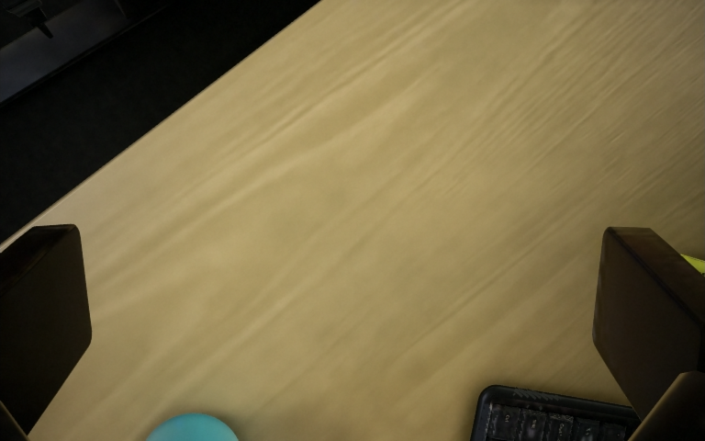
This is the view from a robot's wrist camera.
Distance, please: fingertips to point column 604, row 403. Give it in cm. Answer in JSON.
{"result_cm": 42}
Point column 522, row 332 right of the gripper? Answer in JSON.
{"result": true}
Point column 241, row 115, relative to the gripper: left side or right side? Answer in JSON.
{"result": "left"}
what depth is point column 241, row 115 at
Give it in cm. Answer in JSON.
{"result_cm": 47}
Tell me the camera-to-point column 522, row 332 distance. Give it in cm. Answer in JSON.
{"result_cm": 51}
